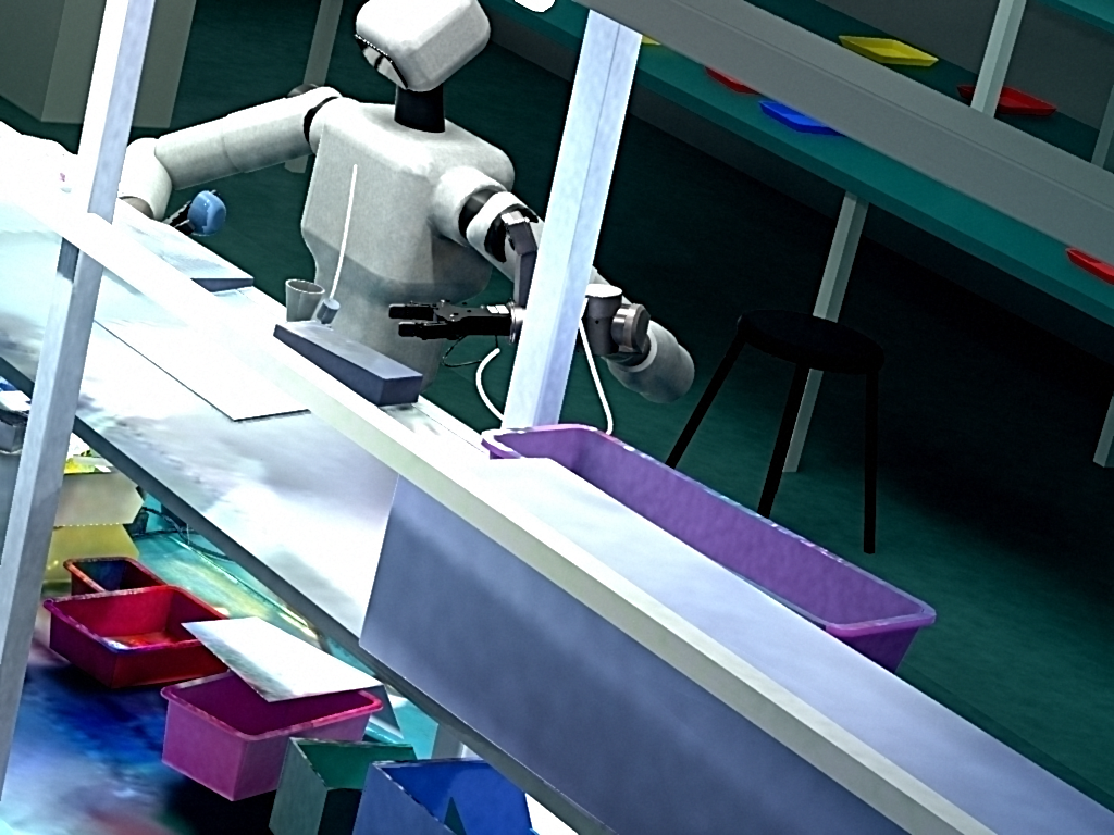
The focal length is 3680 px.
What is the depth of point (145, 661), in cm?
439.6
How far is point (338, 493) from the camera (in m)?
3.854
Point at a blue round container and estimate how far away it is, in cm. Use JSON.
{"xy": [207, 221], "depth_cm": 500.4}
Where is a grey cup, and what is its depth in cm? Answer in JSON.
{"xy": [302, 296], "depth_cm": 436.8}
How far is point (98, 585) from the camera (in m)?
4.563
